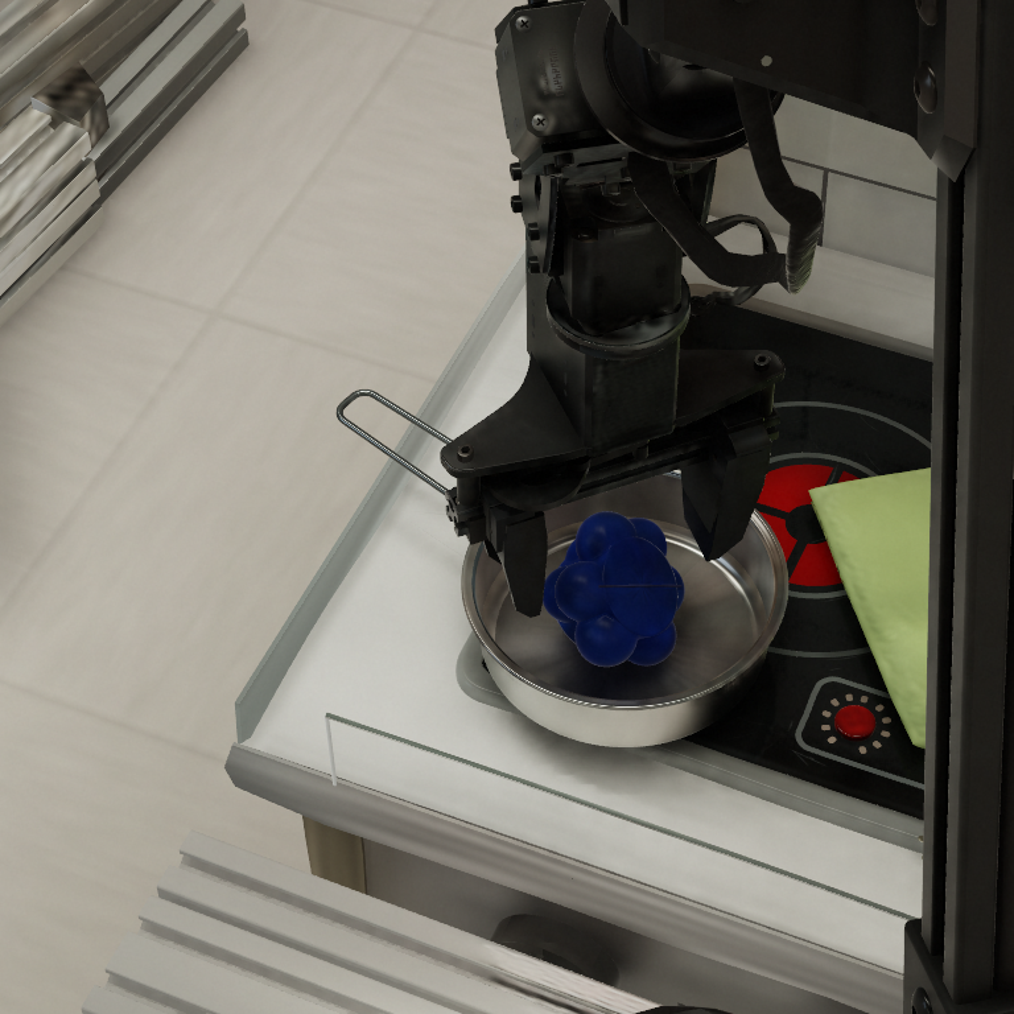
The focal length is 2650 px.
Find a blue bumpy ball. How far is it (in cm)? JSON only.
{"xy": [629, 611], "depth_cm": 78.8}
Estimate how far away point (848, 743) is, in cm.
79.1
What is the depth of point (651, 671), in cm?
80.9
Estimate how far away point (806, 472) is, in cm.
86.3
